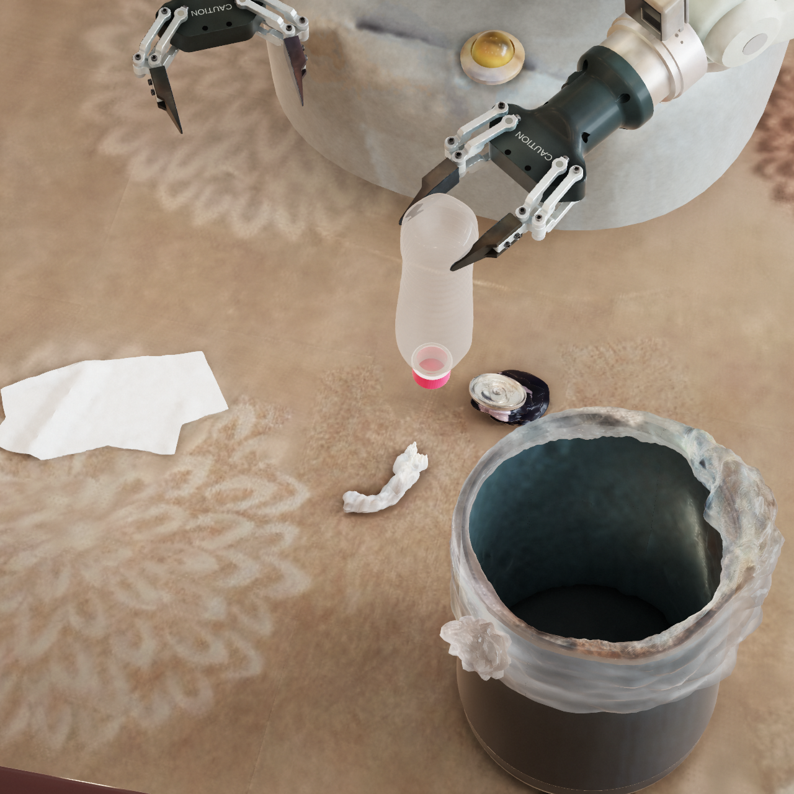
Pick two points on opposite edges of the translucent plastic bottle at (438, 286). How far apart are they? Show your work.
True size ≈ 5.4 cm
Endpoints: (400, 284), (472, 288)
Apparent size = sqrt((472 - 400)^2 + (288 - 284)^2) = 72 px
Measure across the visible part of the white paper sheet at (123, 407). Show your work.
True size ≈ 21.2 cm
Endpoints: (5, 417), (224, 399)
Apparent size = sqrt((224 - 5)^2 + (417 - 399)^2) = 220 px
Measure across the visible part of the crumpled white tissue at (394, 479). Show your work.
True size ≈ 8.8 cm
Endpoints: (352, 511), (427, 456)
Apparent size = sqrt((427 - 352)^2 + (511 - 456)^2) = 93 px
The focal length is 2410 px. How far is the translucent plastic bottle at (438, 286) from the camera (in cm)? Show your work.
Distance = focal length * true size / apparent size = 2410 * 5.4 / 72 = 180.8 cm
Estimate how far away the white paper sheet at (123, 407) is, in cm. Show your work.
Distance = focal length * true size / apparent size = 2410 * 21.2 / 220 = 232.2 cm
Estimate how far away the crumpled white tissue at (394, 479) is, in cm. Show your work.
Distance = focal length * true size / apparent size = 2410 * 8.8 / 93 = 228.0 cm
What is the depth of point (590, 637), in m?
2.182
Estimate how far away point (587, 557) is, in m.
2.180
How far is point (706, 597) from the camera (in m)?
2.093
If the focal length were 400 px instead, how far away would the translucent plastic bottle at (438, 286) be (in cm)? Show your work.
Distance = focal length * true size / apparent size = 400 * 5.4 / 72 = 30.0 cm
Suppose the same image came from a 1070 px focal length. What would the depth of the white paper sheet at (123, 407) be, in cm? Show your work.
Distance = focal length * true size / apparent size = 1070 * 21.2 / 220 = 103.1 cm
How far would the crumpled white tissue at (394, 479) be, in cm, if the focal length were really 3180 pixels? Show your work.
Distance = focal length * true size / apparent size = 3180 * 8.8 / 93 = 300.9 cm
